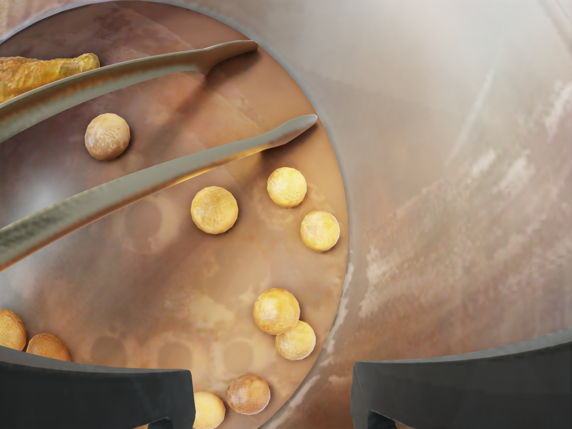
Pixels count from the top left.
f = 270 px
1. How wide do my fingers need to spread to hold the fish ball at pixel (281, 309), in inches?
1.0 in
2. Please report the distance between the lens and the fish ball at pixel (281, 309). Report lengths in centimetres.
13.8 cm
